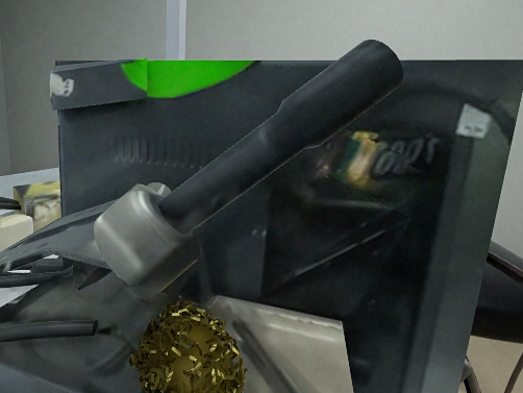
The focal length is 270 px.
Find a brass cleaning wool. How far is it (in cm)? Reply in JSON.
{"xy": [200, 373], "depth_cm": 8.0}
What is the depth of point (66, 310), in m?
0.127
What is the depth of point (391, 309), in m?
0.131
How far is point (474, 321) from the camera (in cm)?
57.3
